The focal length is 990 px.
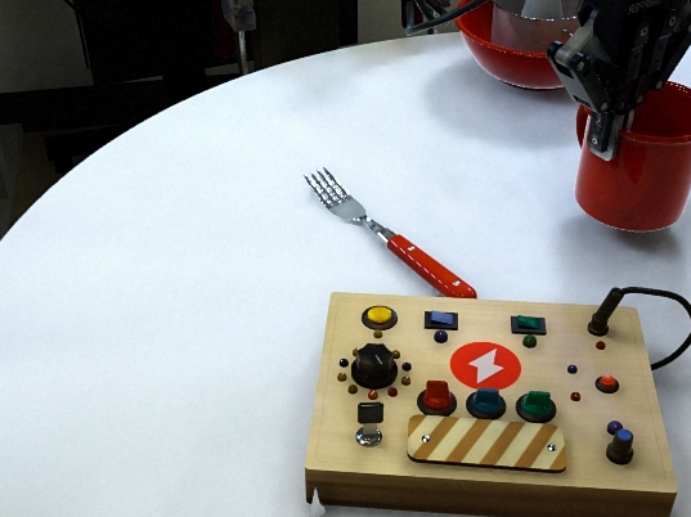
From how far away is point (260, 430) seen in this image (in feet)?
1.917

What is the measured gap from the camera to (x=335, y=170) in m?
0.811

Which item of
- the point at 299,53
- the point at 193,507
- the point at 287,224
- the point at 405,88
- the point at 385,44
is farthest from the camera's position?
the point at 299,53

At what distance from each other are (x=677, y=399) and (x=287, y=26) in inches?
24.87

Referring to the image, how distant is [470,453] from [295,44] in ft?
2.174

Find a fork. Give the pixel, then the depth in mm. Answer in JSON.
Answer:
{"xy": [431, 274], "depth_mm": 683}

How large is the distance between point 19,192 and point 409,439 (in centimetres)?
176.4

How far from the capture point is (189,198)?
2.560ft

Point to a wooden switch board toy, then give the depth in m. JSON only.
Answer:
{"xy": [452, 387], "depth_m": 0.570}

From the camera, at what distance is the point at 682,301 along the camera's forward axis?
57.6 cm

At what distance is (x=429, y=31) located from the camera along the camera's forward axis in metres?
1.031

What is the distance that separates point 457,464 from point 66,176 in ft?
1.452

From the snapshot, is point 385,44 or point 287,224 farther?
point 385,44

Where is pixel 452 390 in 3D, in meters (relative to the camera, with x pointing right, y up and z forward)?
(0.062, -0.076, 0.568)

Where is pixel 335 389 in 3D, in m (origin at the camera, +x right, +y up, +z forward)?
(-0.006, -0.076, 0.570)

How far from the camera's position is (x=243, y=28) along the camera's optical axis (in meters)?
0.939

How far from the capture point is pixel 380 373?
1.860 ft

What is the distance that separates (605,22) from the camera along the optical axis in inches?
23.41

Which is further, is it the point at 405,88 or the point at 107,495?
the point at 405,88
